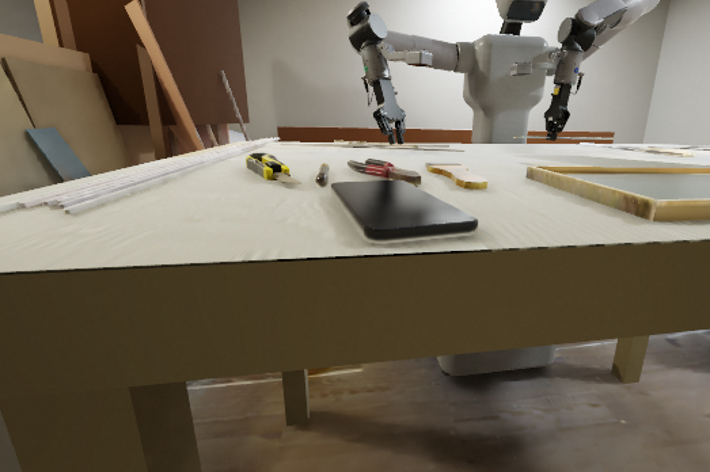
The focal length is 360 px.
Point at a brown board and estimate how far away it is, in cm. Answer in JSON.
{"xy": [188, 133], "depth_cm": 156.6}
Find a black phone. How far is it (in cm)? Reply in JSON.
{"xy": [416, 209], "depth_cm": 26.0}
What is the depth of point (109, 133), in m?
1.453
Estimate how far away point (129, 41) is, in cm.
142.4
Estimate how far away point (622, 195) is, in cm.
30.9
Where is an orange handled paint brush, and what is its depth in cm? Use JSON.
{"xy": [474, 182], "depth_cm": 38.8}
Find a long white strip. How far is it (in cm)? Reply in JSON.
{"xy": [78, 209], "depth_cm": 27.1}
